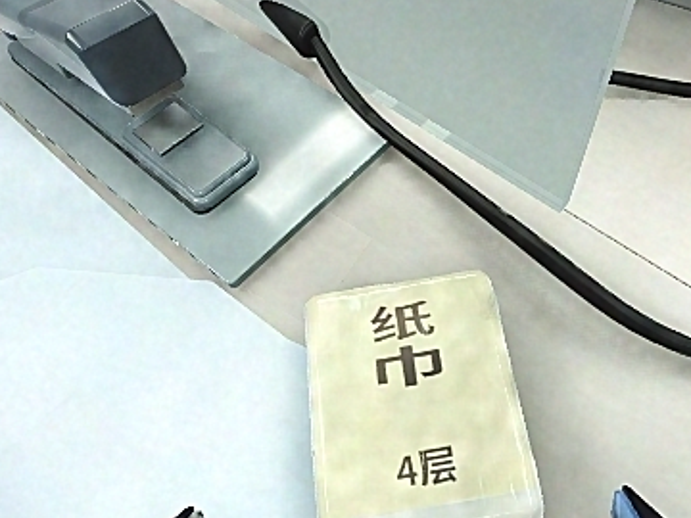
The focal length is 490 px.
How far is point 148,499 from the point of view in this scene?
154 millimetres

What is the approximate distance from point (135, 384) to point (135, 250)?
0.180 ft

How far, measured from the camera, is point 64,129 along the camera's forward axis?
0.812 feet

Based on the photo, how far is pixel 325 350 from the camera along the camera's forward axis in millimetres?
142

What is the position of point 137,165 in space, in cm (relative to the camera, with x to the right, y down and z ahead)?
(-7.6, -3.1, 22.9)

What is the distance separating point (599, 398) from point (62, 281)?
0.642ft

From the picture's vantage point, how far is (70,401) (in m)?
0.179

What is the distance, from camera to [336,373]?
0.137 metres

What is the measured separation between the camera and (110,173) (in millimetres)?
229

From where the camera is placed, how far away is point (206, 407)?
0.168 meters

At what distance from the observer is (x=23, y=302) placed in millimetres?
205

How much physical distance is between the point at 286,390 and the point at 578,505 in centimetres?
10.0

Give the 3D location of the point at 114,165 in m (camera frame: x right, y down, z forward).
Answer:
(-0.085, -0.031, 0.231)

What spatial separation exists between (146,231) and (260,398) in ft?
0.284
